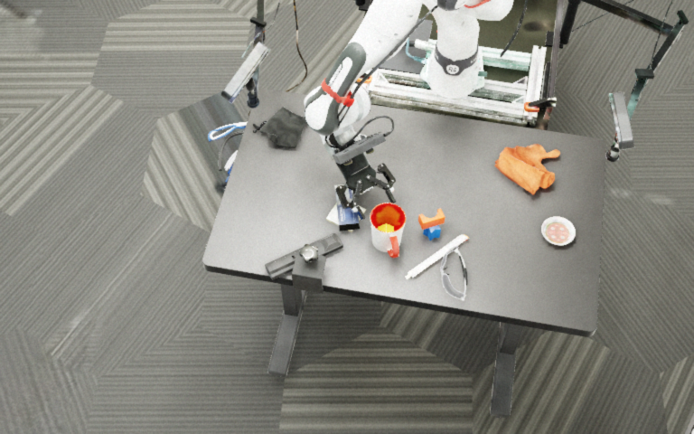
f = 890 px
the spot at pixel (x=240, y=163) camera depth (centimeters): 242
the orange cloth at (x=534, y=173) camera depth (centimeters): 236
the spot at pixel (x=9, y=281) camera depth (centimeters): 320
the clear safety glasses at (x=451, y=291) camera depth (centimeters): 218
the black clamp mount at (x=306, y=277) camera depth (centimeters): 218
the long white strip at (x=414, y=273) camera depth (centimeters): 222
